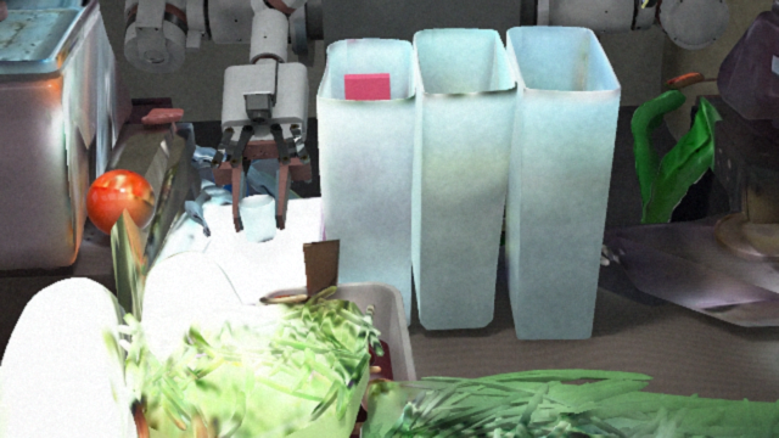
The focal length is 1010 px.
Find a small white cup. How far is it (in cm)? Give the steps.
Pixel: (259, 218)
Opposite edges: (242, 222), (275, 215)
Apparent size = √((275 - 242)² + (222 - 215)²) = 34 px
Actual size ≈ 3.0 cm
Distance = focal length × actual size / apparent size = 1010 × 3.0 / 34 = 89.1 cm
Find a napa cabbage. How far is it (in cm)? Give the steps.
Pixel: (164, 288)
Opposite edges: (143, 288), (227, 275)
Apparent size = √((227 - 143)² + (288 - 275)²) = 85 px
Actual size ≈ 6.5 cm
Distance = focal length × actual size / apparent size = 1010 × 6.5 / 85 = 77.2 cm
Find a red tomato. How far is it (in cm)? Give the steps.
Pixel: (100, 203)
Opposite edges: (86, 206), (154, 194)
Apparent size = √((154 - 86)² + (206 - 194)²) = 69 px
Actual size ≈ 5.9 cm
Distance = focal length × actual size / apparent size = 1010 × 5.9 / 69 = 86.4 cm
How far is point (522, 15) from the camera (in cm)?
140.6
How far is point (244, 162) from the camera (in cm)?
101.4
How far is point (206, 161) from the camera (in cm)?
111.8
